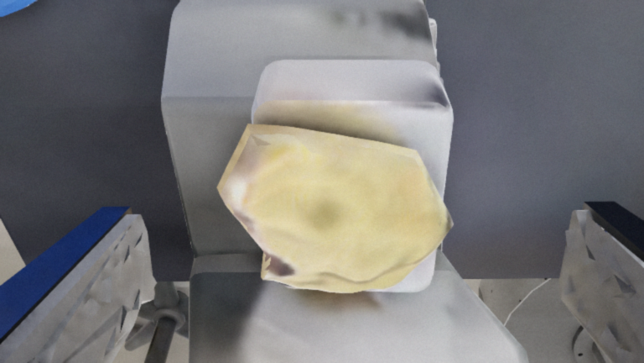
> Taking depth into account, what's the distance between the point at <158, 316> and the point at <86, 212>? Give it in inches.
46.1 inches
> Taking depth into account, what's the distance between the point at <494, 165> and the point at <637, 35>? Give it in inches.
2.1 inches
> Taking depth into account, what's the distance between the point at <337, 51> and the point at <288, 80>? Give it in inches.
0.9 inches
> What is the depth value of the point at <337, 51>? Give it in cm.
10.9 centimetres
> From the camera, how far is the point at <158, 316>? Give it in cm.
125.0 centimetres
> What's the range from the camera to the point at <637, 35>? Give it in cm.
13.5 centimetres
